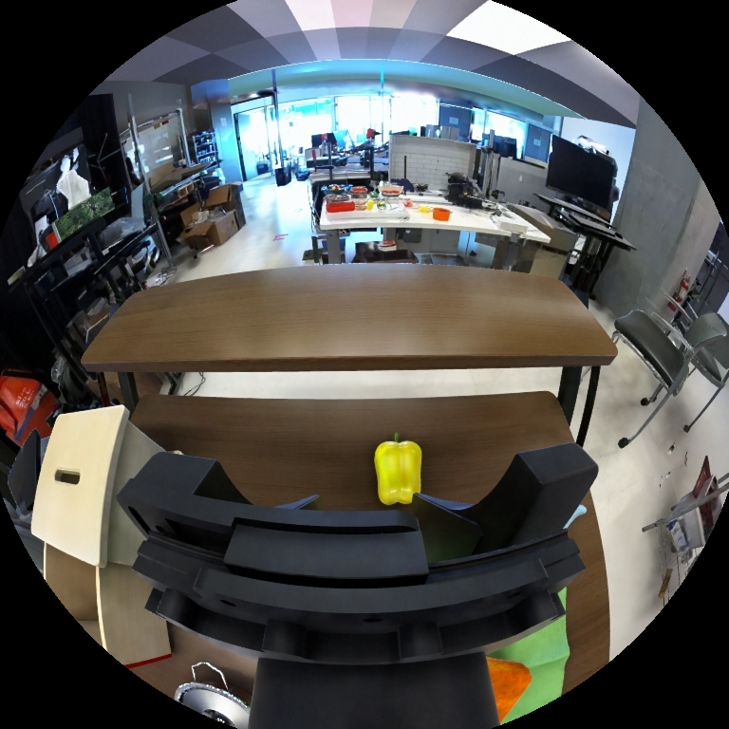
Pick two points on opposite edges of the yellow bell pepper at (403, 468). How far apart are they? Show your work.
Actual span ≈ 4.0 cm
Opposite edges: (375, 468), (420, 468)
Span in the image = 420 - 375 = 45 px
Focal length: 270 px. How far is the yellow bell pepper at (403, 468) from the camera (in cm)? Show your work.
Distance = focal length × actual span / span in the image = 270 × 4.0 / 45 = 24.0 cm
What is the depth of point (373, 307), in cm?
22.8
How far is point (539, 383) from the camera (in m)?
1.193
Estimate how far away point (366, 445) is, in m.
0.277
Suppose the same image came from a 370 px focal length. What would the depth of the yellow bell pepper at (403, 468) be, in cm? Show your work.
Distance = focal length × actual span / span in the image = 370 × 4.0 / 45 = 32.9 cm
